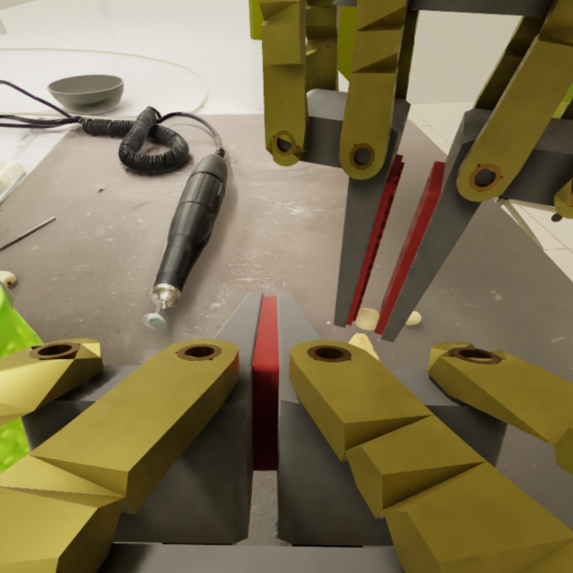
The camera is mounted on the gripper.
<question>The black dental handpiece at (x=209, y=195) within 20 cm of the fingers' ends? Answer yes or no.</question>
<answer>yes</answer>
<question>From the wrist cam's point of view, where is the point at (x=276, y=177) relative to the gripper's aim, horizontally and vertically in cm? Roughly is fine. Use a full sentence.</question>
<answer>Lining the jaws up with the point at (x=276, y=177) requires a translation of 0 cm to the right and 7 cm up.</answer>
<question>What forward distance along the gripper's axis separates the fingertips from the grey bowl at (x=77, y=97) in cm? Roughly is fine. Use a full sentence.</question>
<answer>The forward offset of the grey bowl from the gripper's fingertips along the approach axis is 34 cm.</answer>
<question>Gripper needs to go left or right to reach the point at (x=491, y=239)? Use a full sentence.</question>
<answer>To line up with the point at (x=491, y=239), the gripper must shift right.</answer>
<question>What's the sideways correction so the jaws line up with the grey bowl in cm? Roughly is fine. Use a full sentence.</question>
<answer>The side-to-side move that centers the gripper on the grey bowl is 23 cm to the left.</answer>
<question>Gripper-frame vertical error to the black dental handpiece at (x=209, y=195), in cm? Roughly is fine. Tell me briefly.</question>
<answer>It's 5 cm up.</answer>
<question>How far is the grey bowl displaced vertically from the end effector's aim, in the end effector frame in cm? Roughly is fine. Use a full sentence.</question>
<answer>The up/down move of the end effector in its own frame that lines it up with the grey bowl is 17 cm up.</answer>
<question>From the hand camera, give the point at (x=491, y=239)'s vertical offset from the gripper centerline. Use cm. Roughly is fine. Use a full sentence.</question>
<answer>According to the wrist camera, the point at (x=491, y=239) sits relative to the claw's center line at 2 cm up.</answer>
